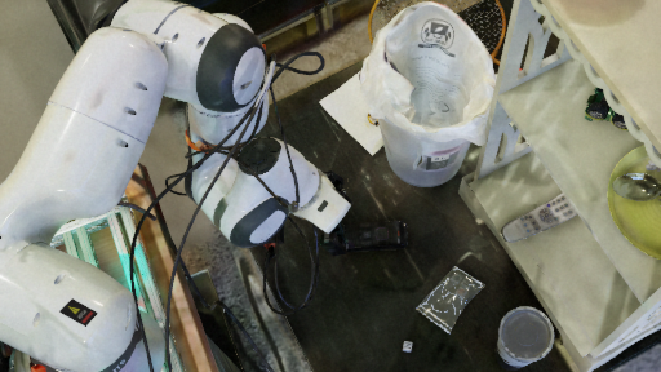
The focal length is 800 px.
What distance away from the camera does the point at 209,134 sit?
1094mm

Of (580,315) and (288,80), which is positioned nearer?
(580,315)

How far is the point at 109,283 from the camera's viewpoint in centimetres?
81.8

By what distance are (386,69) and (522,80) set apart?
0.752ft

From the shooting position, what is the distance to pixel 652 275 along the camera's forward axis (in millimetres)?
1101

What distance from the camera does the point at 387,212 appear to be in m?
1.594

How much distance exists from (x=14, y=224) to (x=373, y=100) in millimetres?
691

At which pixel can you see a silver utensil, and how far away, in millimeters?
(652, 190), 1140 millimeters

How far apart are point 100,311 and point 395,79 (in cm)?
71.7

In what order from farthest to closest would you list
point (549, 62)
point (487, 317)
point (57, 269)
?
point (487, 317) → point (549, 62) → point (57, 269)

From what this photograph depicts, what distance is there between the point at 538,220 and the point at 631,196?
1.049 ft

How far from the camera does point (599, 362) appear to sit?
139.6 centimetres

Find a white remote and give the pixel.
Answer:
(555, 215)

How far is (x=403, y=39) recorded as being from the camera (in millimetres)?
1404

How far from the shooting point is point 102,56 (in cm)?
82.5

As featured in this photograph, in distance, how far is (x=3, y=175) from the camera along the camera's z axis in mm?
2139

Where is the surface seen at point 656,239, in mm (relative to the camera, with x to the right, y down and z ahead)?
(453, 74, 1117)

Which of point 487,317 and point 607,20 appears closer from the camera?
point 607,20

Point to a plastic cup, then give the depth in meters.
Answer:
[528, 327], 1.328 meters

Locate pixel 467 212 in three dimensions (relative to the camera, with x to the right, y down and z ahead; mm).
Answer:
(271, 52, 1582)

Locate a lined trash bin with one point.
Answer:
(409,78)

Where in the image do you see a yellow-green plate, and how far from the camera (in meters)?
(631, 225), 1.128 meters
